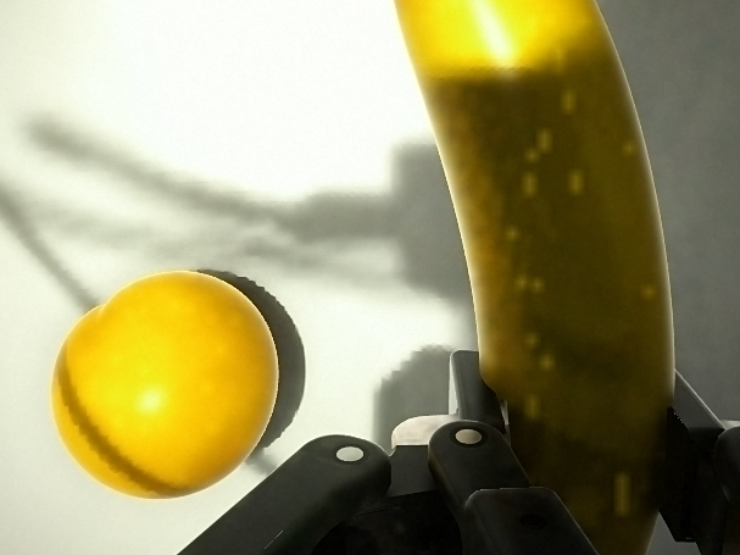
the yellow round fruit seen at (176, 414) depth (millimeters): 190
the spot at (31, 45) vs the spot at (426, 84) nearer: spot at (426, 84)
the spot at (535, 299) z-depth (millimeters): 131
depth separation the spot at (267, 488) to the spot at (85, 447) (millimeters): 88
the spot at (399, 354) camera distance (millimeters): 242
